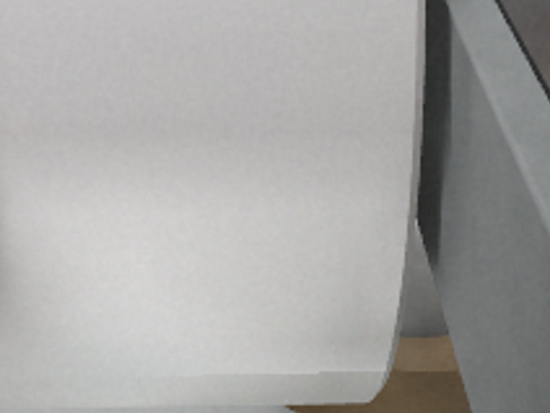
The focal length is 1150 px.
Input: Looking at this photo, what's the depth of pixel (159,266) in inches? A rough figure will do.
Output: 3
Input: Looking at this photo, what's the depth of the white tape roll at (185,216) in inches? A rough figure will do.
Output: 3
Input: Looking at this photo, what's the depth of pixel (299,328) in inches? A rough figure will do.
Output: 3
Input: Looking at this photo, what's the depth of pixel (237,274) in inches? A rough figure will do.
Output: 3
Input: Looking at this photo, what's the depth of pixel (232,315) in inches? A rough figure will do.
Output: 3
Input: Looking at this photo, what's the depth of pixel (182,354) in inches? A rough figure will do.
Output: 3
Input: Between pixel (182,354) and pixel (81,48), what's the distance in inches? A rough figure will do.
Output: 1
